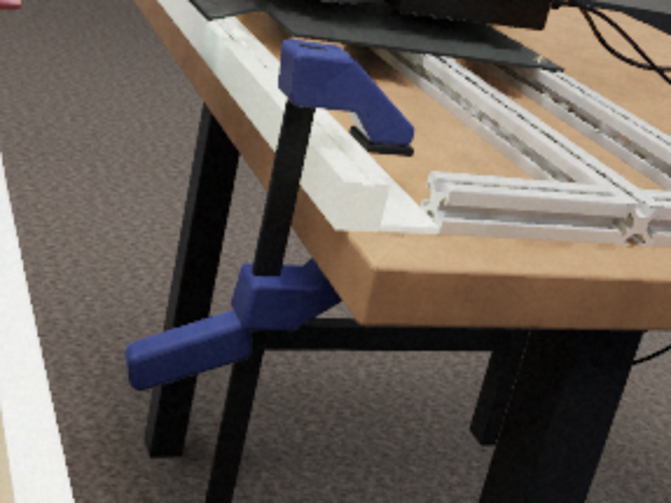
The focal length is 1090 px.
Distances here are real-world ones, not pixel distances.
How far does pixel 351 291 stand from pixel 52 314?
1035 millimetres

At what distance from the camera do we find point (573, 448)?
488 mm

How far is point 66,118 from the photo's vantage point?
2.052 m

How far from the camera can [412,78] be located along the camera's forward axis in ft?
2.143

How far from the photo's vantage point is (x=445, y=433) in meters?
1.309

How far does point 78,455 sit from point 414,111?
676 millimetres

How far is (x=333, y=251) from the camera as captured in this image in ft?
1.399

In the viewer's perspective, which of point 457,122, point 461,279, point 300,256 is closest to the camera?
point 461,279

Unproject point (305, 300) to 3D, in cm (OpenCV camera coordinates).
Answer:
(-1.3, 2.1, 46.5)

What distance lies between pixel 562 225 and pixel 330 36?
22.6 cm

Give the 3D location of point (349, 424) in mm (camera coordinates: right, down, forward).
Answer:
(17, 202, 1285)

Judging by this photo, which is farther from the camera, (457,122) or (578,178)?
(457,122)

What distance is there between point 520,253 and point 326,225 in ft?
0.257

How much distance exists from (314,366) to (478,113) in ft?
2.756

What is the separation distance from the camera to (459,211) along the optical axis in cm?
43.7

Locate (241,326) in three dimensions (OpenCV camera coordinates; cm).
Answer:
(-3.9, 3.1, 46.2)

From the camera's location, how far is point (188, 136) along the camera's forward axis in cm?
210.1

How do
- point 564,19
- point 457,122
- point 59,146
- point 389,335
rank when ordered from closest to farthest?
point 457,122 → point 564,19 → point 389,335 → point 59,146

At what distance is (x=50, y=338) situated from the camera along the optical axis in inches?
52.19

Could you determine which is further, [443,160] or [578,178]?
[443,160]

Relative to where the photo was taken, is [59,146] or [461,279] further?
[59,146]

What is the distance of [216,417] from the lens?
4.077ft

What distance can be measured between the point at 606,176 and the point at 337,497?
72.9cm
